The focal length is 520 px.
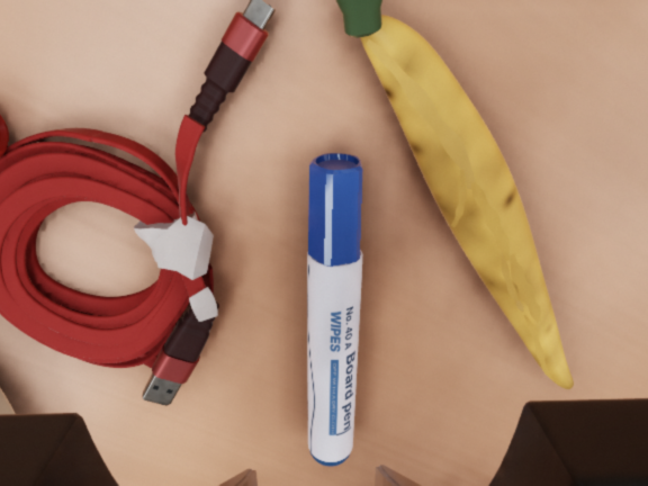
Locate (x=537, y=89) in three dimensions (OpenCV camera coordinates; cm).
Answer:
(6.3, -4.5, 15.3)

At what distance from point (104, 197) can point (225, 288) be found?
0.172ft

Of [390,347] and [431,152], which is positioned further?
[390,347]

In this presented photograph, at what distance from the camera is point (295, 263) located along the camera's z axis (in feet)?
0.597

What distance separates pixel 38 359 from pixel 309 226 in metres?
0.126

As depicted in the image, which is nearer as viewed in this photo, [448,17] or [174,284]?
[448,17]

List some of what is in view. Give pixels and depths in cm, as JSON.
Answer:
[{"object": "board pen", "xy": [330, 417], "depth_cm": 19.2}, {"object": "coiled red usb cable", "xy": [92, 318], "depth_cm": 18.4}]

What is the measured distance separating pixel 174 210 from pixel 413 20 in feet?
0.295

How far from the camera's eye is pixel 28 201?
0.158 m

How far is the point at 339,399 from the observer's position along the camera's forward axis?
0.618 ft

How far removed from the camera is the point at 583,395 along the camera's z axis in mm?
212

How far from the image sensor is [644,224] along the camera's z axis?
174mm

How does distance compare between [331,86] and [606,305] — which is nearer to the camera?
[331,86]

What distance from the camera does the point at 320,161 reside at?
0.157 metres

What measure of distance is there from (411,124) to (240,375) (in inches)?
4.80

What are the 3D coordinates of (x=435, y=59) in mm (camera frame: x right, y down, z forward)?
(29, -47, 133)

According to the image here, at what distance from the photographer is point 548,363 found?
179 mm

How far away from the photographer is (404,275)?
7.25 inches
